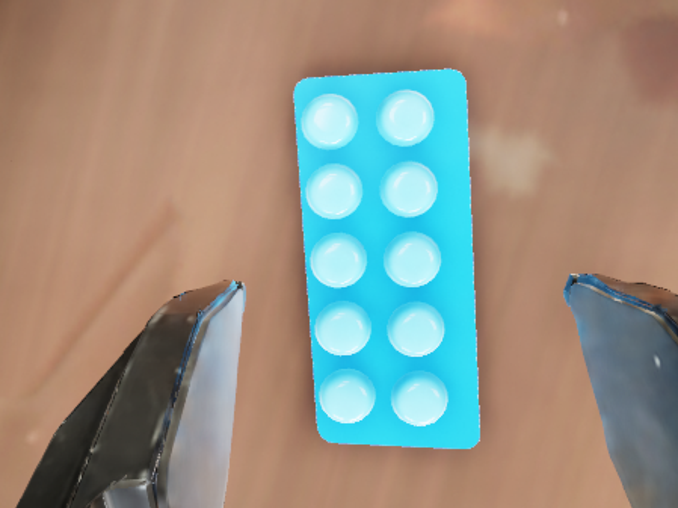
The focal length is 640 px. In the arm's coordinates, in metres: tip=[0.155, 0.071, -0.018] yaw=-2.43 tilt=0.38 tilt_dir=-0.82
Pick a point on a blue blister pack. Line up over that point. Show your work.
Blue blister pack: at (384, 133)
Spot straight below the gripper: (388, 250)
Error right in the image ≈ -0.001 m
Error up in the image ≈ 0.028 m
Image right, in the arm's axes = (cos(yaw), sin(yaw)) = (cos(-2.43), sin(-2.43)) = (-0.757, -0.653)
Image up, in the arm's axes = (-sin(yaw), cos(yaw)) = (0.653, -0.757)
Move = error right · image right + error up · image up = -0.001 · (-0.757, -0.653) + 0.028 · (0.653, -0.757) = (0.019, -0.021) m
Target = tip + move = (0.155, 0.071) + (0.019, -0.021) = (0.174, 0.050) m
Distance to move = √(0.019² + (-0.021)²) = 0.028 m
Lined up before the move (within 0.02 m)? 0.028 ≥ 0.02, so no
